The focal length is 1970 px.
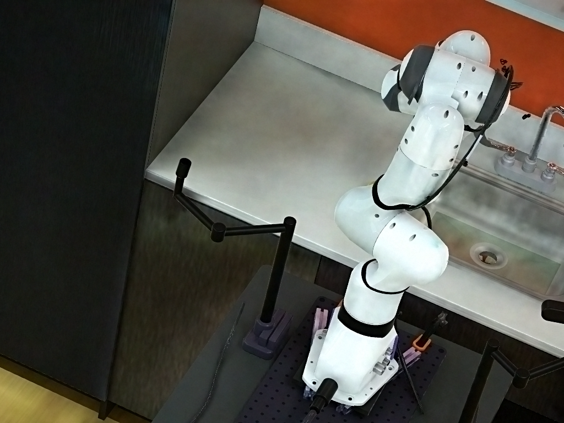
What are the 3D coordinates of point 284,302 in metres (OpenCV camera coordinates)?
(0.005, 0.196, 4.241)

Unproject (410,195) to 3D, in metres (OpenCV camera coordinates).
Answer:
(0.246, -0.031, 3.772)

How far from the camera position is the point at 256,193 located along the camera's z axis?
4.468m

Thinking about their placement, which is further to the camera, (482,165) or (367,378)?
(482,165)

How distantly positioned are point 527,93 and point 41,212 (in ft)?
3.898

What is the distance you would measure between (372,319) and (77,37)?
3.062ft

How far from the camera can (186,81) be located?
14.729 feet

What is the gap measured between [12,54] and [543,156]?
1.296 metres

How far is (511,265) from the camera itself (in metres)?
4.614

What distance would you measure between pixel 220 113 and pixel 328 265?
510 millimetres

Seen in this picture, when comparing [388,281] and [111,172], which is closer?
[388,281]

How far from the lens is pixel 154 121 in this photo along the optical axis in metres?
4.374

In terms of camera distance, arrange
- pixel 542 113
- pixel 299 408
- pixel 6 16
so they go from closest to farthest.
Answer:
1. pixel 299 408
2. pixel 6 16
3. pixel 542 113

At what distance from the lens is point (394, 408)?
4038 mm

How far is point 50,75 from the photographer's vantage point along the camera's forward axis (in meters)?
4.400

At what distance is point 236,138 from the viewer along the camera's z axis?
181.23 inches

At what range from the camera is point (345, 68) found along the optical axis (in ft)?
15.872
